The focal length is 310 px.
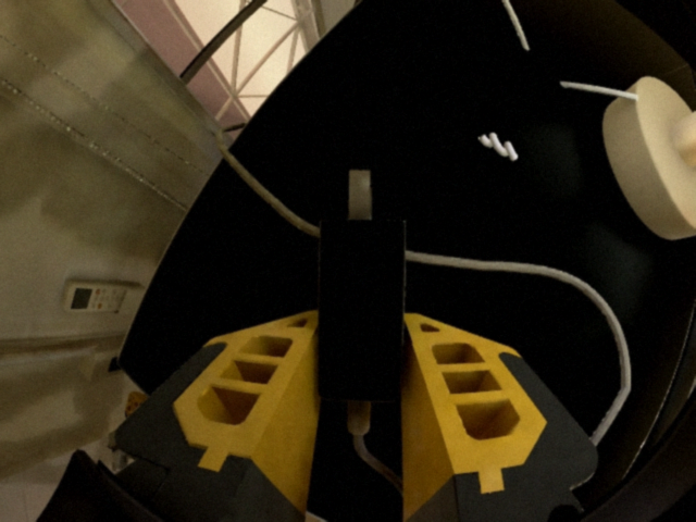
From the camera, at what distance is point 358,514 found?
0.10m

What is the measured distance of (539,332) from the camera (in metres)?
0.10

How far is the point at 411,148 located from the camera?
12.0 centimetres

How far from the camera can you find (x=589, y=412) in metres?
0.10

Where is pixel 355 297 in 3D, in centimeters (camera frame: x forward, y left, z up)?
(7.6, -0.2, -0.9)

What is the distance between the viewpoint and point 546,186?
11.3 centimetres

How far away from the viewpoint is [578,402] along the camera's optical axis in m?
0.10

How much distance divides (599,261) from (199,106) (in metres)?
0.48

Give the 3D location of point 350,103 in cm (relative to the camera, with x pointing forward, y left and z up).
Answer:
(12.6, -0.1, 7.0)

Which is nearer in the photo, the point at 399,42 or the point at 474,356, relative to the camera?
the point at 474,356

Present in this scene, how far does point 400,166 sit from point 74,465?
0.13m

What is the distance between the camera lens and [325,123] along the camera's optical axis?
4.93 inches

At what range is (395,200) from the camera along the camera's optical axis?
0.12m

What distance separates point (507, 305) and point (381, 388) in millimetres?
65

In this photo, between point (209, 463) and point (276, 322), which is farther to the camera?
point (276, 322)

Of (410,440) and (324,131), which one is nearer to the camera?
(410,440)

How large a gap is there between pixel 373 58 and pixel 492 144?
75 millimetres

